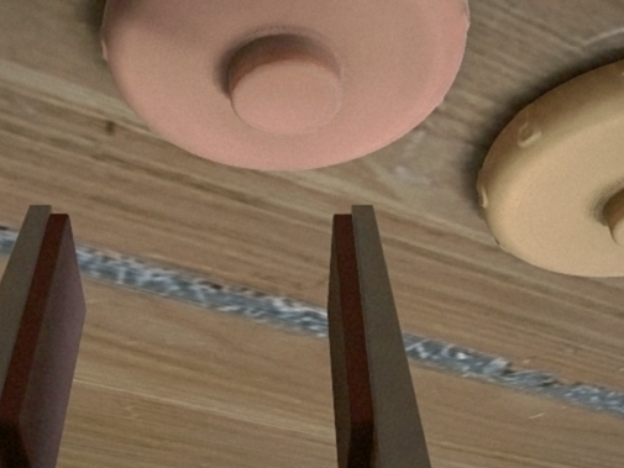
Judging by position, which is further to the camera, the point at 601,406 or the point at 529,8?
the point at 601,406

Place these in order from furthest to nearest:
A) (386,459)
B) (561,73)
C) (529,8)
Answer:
(561,73) > (529,8) > (386,459)

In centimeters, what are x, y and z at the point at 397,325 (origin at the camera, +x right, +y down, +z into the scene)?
(1.2, 1.3, 13.2)

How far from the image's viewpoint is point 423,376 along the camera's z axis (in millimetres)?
405

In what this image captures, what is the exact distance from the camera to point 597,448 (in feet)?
1.59

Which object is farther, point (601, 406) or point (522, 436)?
point (522, 436)

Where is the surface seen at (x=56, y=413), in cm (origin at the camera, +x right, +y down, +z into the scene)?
(-3.9, 2.7, 14.0)

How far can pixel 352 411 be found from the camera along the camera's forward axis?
122 millimetres

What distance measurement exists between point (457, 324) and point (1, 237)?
0.569 feet

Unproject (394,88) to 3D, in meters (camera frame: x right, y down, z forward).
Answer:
(0.020, -0.035, 0.224)

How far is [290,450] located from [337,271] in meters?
0.35

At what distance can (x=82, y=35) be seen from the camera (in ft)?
0.75

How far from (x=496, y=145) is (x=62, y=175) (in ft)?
0.42

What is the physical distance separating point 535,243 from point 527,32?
7.4cm

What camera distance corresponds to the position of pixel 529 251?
28.9 centimetres

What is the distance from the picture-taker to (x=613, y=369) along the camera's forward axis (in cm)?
40.6

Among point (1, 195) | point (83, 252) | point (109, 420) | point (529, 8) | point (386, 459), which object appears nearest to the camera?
point (386, 459)

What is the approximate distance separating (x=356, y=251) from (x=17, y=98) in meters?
0.14

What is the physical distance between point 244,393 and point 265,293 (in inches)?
3.52

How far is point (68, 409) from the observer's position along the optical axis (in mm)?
423

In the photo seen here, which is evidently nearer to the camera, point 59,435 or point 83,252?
point 59,435

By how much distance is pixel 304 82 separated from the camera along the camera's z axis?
20.7 cm

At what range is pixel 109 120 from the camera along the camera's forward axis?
0.841 feet
